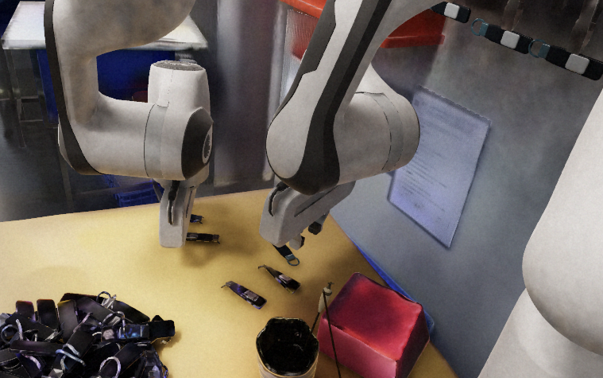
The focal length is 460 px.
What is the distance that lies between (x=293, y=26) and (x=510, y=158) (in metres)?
0.86

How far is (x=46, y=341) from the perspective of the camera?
533 mm

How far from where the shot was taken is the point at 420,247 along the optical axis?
3.898ft

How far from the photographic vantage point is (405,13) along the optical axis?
14.90 inches

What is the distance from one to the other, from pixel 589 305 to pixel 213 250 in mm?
607

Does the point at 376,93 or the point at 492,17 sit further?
the point at 492,17

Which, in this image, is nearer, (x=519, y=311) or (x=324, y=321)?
(x=519, y=311)

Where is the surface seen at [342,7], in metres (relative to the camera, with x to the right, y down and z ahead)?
(0.035, -0.153, 0.389)

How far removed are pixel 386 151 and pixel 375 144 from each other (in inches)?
0.81

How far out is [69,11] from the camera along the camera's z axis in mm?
403

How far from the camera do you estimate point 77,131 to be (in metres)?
0.54

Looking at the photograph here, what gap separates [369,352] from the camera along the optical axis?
0.58 metres

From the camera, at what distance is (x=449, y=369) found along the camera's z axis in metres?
0.62

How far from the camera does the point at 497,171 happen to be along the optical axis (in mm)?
949

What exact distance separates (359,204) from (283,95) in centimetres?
51.6

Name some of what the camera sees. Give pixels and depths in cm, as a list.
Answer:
- overhead rack [579,34]: 48.9 cm
- white cup [271,355]: 54.3 cm

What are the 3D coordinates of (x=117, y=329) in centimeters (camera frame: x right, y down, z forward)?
(-22.5, 17.3, 56.5)

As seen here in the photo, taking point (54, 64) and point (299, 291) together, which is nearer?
point (54, 64)
